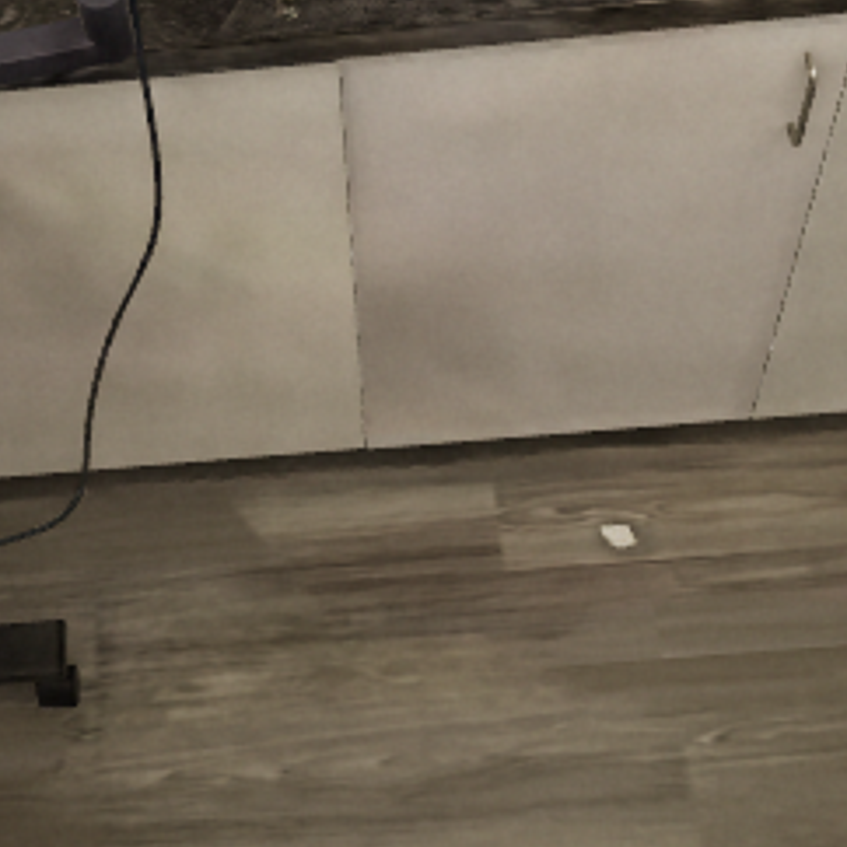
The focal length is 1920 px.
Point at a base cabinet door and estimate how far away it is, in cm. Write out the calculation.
Position in the image: (561, 271)
Endpoints: (354, 251), (804, 215)
Size in the image = √((804 - 354)² + (251 - 215)²) = 451 px
True size ≈ 44.7 cm
Distance from the camera = focal length · true size / size in the image = 1920 · 44.7 / 451 = 190.3 cm
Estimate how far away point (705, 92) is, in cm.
173.0
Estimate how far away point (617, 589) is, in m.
2.259
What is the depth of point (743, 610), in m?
2.232
